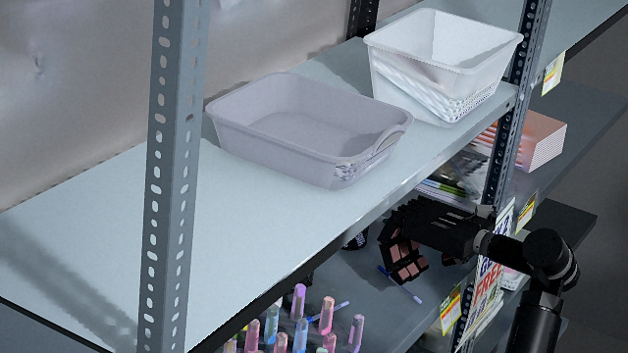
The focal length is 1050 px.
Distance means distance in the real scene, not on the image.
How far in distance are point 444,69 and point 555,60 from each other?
508 millimetres

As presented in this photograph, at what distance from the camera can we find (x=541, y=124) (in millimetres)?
2676

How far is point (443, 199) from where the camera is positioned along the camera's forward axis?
2394 millimetres

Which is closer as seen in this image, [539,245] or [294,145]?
[294,145]

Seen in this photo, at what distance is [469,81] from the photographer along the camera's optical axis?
1.783 meters

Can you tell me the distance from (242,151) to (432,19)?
1.940 ft

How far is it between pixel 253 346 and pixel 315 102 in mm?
433

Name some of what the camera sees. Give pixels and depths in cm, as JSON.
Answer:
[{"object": "white offer sign", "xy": [494, 272], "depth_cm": 227.7}, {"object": "grey plastic basket", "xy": [311, 152], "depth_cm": 154.4}, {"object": "white plastic basket", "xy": [458, 57], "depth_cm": 202.4}]

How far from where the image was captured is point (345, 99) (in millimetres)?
1767

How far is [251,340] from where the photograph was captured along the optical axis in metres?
1.797

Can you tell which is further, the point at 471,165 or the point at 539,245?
the point at 471,165

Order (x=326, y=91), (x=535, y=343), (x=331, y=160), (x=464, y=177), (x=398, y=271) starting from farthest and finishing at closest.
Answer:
(x=464, y=177)
(x=398, y=271)
(x=326, y=91)
(x=535, y=343)
(x=331, y=160)

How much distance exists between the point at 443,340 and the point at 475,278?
408mm

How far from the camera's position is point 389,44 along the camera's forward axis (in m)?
1.921

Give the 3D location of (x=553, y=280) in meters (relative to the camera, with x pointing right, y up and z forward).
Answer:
(0.396, -0.172, 1.727)

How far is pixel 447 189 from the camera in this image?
235.5cm

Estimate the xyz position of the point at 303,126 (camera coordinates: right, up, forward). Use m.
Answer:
(-0.017, 0.086, 1.772)

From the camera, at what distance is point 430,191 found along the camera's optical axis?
238.7 centimetres
